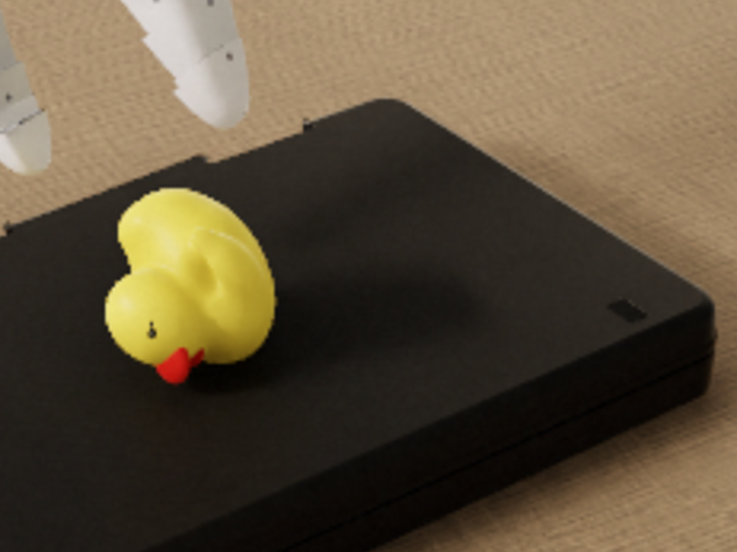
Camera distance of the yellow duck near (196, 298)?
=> 368 millimeters from the camera.
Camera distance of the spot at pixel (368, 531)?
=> 365 millimeters from the camera.
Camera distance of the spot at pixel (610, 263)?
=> 411 millimeters from the camera.
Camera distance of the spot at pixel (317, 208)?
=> 429 millimeters from the camera.
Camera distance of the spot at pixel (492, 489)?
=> 381 millimeters from the camera.
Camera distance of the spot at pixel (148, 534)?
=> 342 millimeters from the camera.
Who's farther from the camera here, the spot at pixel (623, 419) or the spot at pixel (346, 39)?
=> The spot at pixel (346, 39) is deeper.
